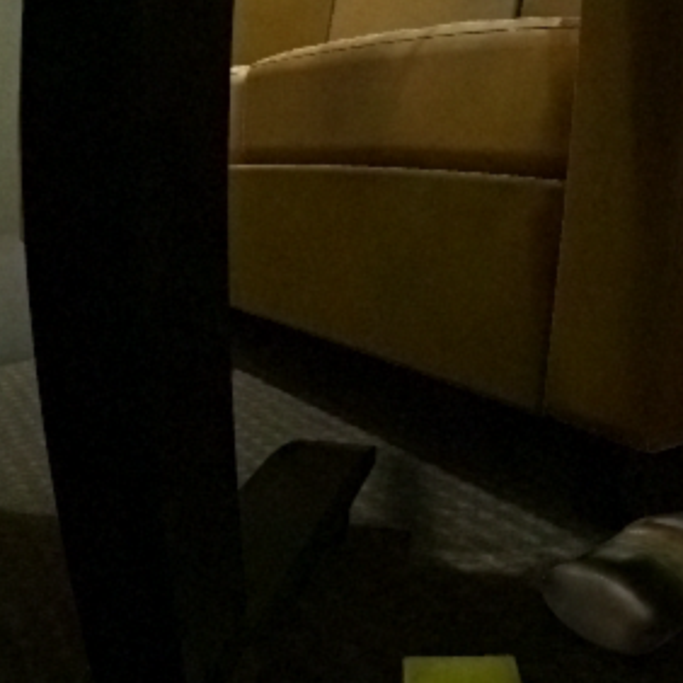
more distant: the bottle at <633, 589> or the surface at <514, 420>: surface at <514, 420>
camera depth of the surface at <277, 151> (centimetres): 95.1
the surface at <141, 272>/the surface at <473, 395> farther from lens: surface at <473, 395>
